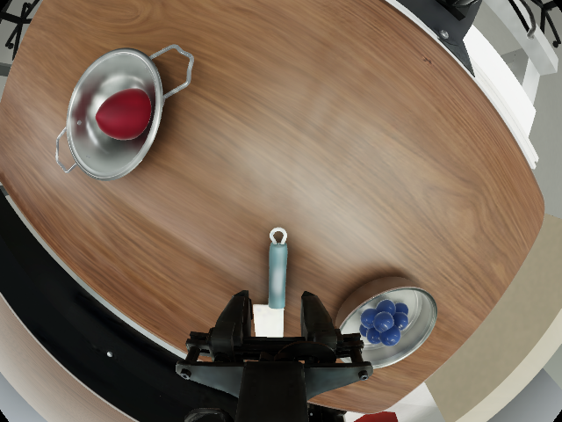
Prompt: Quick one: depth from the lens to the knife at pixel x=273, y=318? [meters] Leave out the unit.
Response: 0.192

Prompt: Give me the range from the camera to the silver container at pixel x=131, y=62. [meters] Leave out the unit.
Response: 0.129

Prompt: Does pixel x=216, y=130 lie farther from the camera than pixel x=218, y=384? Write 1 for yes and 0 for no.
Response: 1

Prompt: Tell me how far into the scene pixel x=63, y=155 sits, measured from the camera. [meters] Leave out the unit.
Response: 0.162

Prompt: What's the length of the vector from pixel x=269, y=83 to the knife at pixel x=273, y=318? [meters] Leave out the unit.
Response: 0.187

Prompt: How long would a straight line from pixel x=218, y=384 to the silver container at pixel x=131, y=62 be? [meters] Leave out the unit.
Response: 0.219

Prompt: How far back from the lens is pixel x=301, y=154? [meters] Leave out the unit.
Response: 0.163

